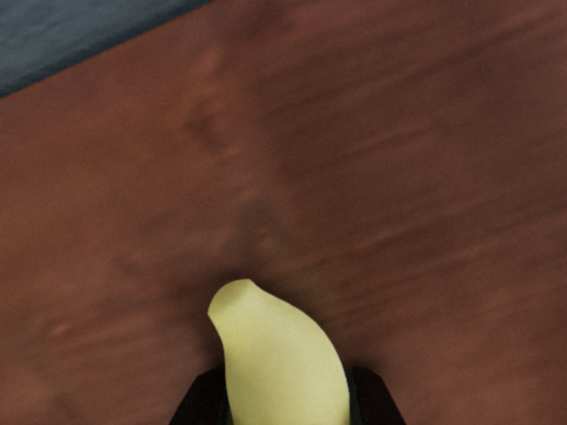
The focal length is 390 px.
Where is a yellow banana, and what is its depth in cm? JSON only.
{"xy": [260, 363], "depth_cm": 9.2}
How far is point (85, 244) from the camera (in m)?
0.116
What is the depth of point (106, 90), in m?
0.105
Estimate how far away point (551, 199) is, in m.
0.115
